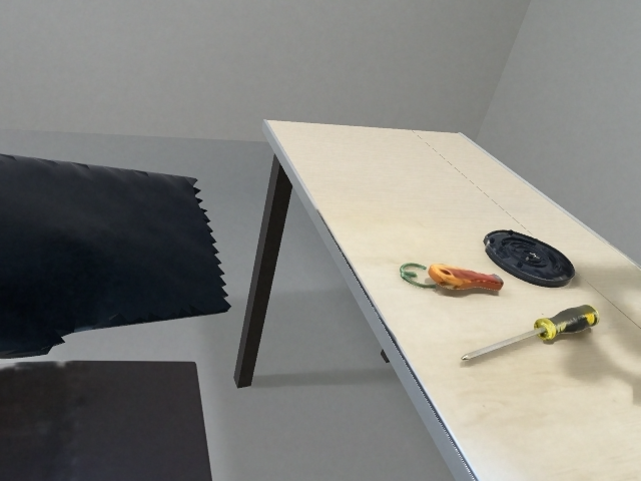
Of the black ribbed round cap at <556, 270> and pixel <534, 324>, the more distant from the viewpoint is the black ribbed round cap at <556, 270>.
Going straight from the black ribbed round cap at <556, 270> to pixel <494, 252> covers 105 millimeters.
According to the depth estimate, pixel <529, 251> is 838 millimeters from the camera.
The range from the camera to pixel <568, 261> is 840 millimeters.
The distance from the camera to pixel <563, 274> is 807 millimeters.
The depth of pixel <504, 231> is 887 millimeters.
